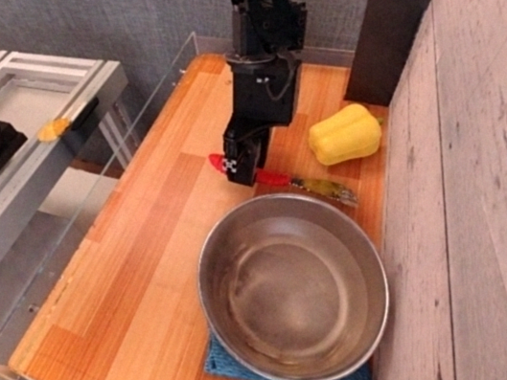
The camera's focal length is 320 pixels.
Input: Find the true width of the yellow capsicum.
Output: Around 0.046 m across.
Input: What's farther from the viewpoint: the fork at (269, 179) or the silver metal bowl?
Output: The fork is the more distant one.
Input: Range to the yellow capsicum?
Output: I'd estimate 0.295 m.
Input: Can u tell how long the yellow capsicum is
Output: It's about 0.070 m long.
